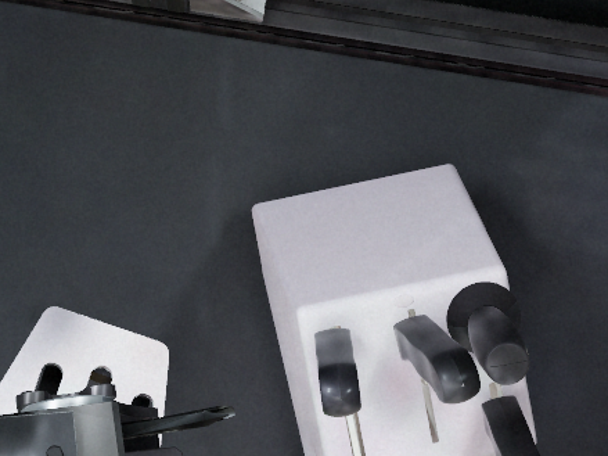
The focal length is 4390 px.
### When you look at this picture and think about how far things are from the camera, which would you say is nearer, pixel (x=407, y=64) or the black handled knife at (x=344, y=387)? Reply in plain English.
Looking at pixel (x=407, y=64) and the black handled knife at (x=344, y=387), the camera sits closer to the black handled knife at (x=344, y=387).

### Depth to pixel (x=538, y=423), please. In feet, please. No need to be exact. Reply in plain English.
Seen from the camera, pixel (x=538, y=423) lies at a depth of 5 ft.

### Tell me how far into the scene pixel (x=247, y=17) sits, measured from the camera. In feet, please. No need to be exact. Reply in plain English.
The distance from the camera to pixel (x=247, y=17) is 5 ft.

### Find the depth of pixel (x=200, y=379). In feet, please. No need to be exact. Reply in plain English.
The estimated depth of pixel (x=200, y=379) from the camera is 5 ft.

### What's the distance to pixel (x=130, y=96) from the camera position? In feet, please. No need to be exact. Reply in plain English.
The z-distance from the camera to pixel (x=130, y=96) is 5 ft.

